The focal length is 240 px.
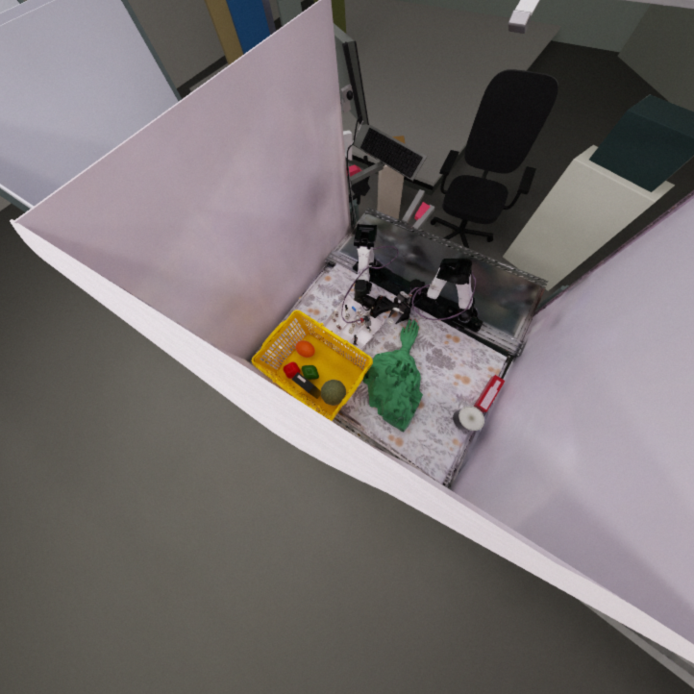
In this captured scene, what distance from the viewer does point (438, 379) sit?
1227 millimetres

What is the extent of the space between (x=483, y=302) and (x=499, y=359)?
343 millimetres

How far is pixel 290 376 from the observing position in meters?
1.241

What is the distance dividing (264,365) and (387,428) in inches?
26.12

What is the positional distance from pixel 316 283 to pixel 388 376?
0.754 m

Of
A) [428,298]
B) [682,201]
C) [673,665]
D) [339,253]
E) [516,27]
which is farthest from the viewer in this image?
[339,253]

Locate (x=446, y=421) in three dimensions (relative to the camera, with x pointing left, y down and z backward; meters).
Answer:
(-0.473, 0.350, -1.155)

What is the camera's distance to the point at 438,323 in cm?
133.3

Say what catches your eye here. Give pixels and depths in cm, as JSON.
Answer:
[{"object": "keyboard", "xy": [390, 158], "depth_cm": 126.6}, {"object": "green crumpled mass", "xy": [388, 374], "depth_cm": 115.8}]

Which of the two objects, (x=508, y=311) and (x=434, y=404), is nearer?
(x=434, y=404)

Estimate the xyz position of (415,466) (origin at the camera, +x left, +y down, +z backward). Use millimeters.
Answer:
(-313, 542, -1113)

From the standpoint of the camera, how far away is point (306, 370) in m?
1.243

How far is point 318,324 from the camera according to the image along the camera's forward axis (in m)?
1.137

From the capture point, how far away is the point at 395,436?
115.2 centimetres

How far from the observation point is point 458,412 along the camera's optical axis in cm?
108.7

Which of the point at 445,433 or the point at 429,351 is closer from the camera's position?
the point at 445,433

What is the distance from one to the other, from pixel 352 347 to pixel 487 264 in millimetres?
1025

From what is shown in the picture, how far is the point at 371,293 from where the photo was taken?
4.710ft
